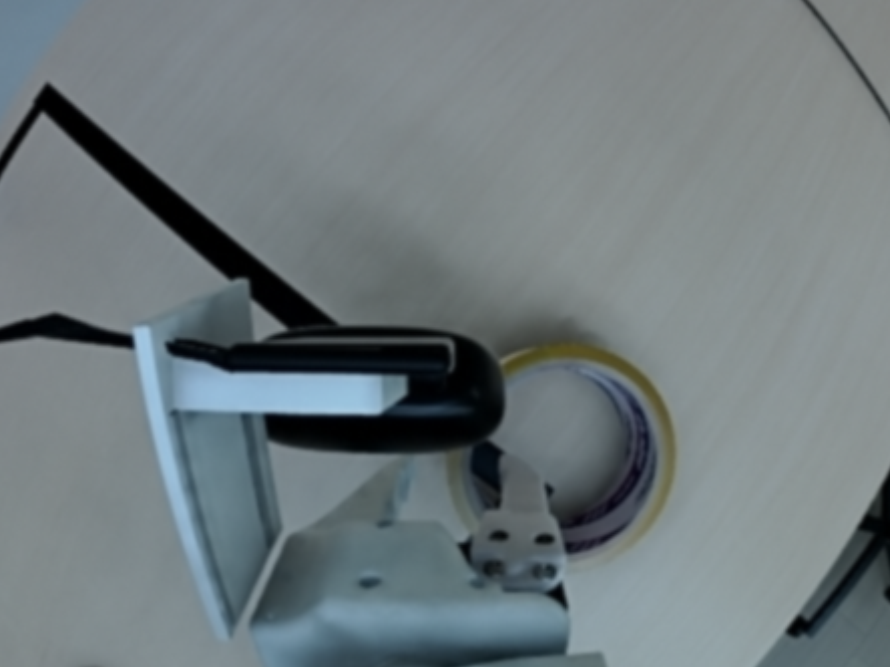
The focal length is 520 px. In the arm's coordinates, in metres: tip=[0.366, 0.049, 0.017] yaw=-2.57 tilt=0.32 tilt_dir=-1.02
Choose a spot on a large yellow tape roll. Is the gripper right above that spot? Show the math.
Large yellow tape roll: pixel (655, 461)
Where the gripper would land: (459, 455)
Gap right in the image ≈ 0.081 m
Gap up in the image ≈ -0.005 m
Image right, in the arm's axes = (cos(yaw), sin(yaw)) = (cos(-2.57), sin(-2.57)) = (-0.841, -0.541)
Image up, in the arm's axes = (-sin(yaw), cos(yaw)) = (0.541, -0.841)
Move = gap right * image right + gap up * image up = 0.081 * (-0.841, -0.541) + (-0.005) * (0.541, -0.841) = (-0.071, -0.040) m
Goal = tip + move = (0.366, 0.049) + (-0.071, -0.040) = (0.295, 0.009) m
Distance to move = sqrt((-0.071)^2 + (-0.040)^2) = 0.081 m
Lined up (within 0.02 m)? 0.081 >= 0.02, so no
